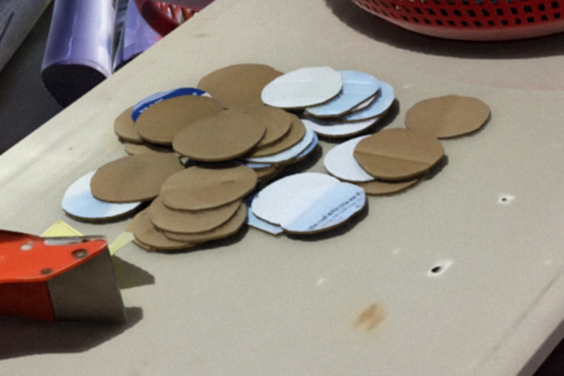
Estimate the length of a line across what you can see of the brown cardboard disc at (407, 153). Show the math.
Real size ~ 5.3 cm
Edges: (352, 153), (444, 153)
Size in the image = 444 - 352 = 92 px
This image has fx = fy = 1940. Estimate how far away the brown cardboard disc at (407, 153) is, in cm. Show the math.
Depth = focal length * real size / size in the image = 1940 * 5.3 / 92 = 111.8 cm
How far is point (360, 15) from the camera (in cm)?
131.0
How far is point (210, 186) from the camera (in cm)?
111.0
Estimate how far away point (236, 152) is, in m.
1.12
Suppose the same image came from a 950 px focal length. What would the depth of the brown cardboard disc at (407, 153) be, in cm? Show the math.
Depth = focal length * real size / size in the image = 950 * 5.3 / 92 = 54.7 cm
